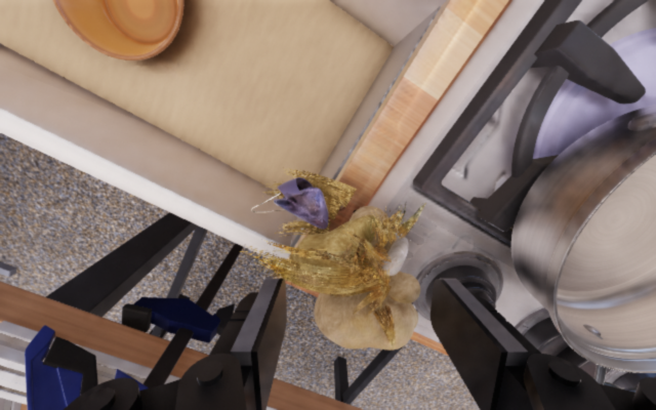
Of the two, the stuffed toy at (342, 268) and the spot at pixel (474, 232), the farther is the spot at pixel (474, 232).
The camera is separated from the spot at pixel (11, 356) by 148 mm.
The range offset of the spot at pixel (92, 14) beyond the spot at pixel (651, 366) is 75 mm.
Subtracting the depth of the spot at pixel (24, 334) from that of the spot at pixel (39, 162) gives 489 mm.
The image puts the spot at pixel (456, 397) at a depth of 1018 mm.
